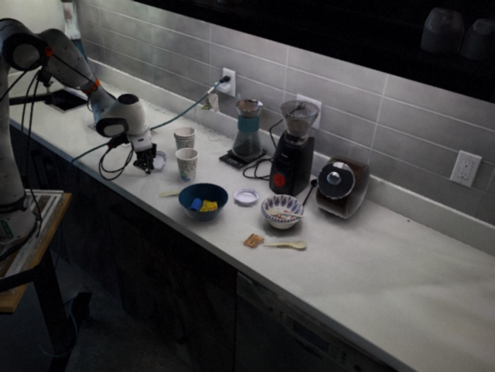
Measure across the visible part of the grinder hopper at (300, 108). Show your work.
Physical size ≈ 13.7 cm
Edges: (280, 108), (319, 108)
Size in pixels = 319 - 280 = 39 px
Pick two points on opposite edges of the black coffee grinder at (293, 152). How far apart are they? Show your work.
Physical size ≈ 14.7 cm
Edges: (275, 150), (313, 156)
Size in pixels = sqrt((313 - 275)^2 + (156 - 150)^2) = 38 px
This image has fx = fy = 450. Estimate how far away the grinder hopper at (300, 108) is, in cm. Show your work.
Distance from the camera = focal length * physical size / size in pixels = 450 * 13.7 / 39 = 158.1 cm
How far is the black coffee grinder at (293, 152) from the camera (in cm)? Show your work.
Distance from the camera = focal length * physical size / size in pixels = 450 * 14.7 / 38 = 174.1 cm
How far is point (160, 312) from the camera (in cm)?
199.6
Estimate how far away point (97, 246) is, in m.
2.142
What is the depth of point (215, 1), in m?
1.505
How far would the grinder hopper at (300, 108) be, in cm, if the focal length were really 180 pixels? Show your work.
Distance from the camera = focal length * physical size / size in pixels = 180 * 13.7 / 39 = 63.2 cm
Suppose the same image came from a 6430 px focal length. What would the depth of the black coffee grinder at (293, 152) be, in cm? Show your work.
Distance from the camera = focal length * physical size / size in pixels = 6430 * 14.7 / 38 = 2487.4 cm
